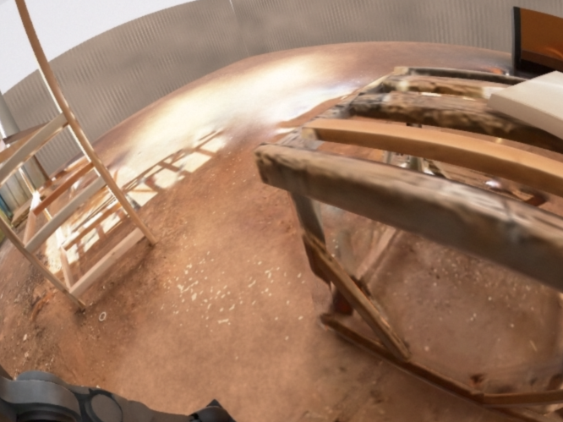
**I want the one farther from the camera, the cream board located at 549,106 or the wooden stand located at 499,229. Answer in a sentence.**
Comparing how far the cream board located at 549,106 and the wooden stand located at 499,229 are from the camera, the farther is the cream board.

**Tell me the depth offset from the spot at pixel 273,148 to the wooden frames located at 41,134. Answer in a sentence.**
How much farther the wooden frames located at 41,134 is than the spot at pixel 273,148 from the camera: 22.5 centimetres.

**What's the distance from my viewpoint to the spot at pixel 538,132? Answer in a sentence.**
From the viewpoint of this photo, the spot at pixel 538,132 is 19.8 centimetres away.

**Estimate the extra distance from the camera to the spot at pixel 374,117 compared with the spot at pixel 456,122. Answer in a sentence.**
Behind the spot at pixel 456,122, at a greater camera distance, sits the spot at pixel 374,117, by 9.2 centimetres.

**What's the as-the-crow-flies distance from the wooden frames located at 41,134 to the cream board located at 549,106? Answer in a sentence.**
The Euclidean distance from the wooden frames located at 41,134 to the cream board located at 549,106 measures 111.6 centimetres.

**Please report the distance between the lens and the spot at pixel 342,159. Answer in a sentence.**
Seen from the camera, the spot at pixel 342,159 lies at a depth of 24.1 centimetres.

